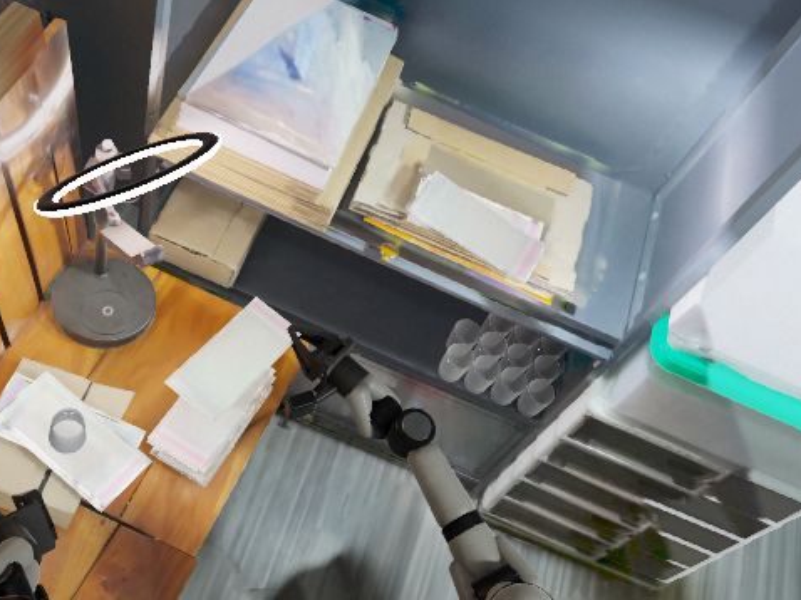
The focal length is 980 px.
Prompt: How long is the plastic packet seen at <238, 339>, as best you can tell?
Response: About 0.20 metres.

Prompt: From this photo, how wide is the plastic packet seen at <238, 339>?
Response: 0.09 metres, roughly.

